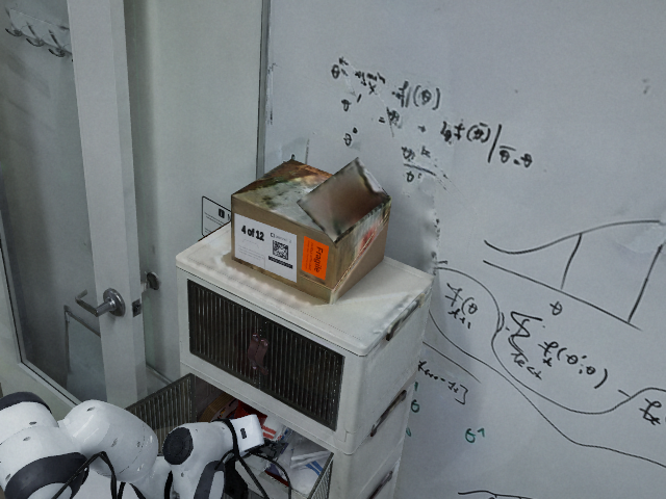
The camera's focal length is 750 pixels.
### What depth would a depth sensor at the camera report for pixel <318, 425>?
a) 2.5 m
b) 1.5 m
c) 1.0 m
b) 1.5 m

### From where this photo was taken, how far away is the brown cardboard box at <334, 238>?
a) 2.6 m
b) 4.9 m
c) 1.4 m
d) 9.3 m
c) 1.4 m

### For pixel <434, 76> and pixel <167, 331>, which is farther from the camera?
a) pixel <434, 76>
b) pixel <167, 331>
b) pixel <167, 331>

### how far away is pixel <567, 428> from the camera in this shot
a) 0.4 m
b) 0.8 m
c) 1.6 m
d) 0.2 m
c) 1.6 m

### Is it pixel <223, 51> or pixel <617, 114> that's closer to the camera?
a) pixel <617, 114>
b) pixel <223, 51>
a) pixel <617, 114>

